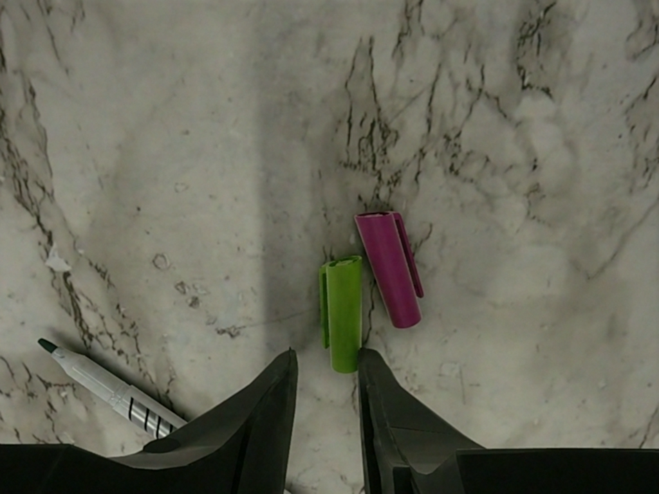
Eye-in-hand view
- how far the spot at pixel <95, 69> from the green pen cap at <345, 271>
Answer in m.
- ~0.101 m
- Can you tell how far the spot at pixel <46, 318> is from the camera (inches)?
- Approximately 6.1 in.
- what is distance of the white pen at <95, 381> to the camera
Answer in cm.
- It's roughly 15.1 cm from the lens.
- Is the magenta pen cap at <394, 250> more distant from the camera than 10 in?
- no
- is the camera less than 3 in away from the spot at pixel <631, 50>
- no
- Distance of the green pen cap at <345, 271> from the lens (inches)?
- The camera is 5.2 in from the green pen cap at <345, 271>.
